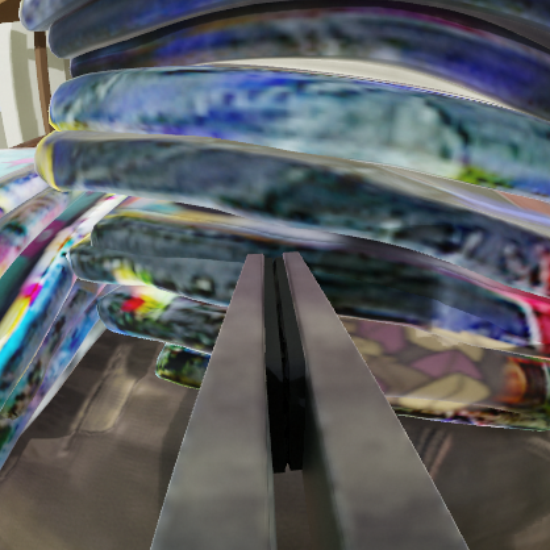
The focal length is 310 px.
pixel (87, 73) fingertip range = 0.094 meters
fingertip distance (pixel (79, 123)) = 0.082 meters
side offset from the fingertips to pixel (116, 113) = Left: 0.043 meters
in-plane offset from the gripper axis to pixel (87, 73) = Left: 0.060 meters / up: 0.071 meters
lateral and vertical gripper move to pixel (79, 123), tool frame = Left: 0.060 meters / up: 0.053 meters
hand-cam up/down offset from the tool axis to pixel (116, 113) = Up: 0.052 meters
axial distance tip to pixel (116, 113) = 0.009 meters
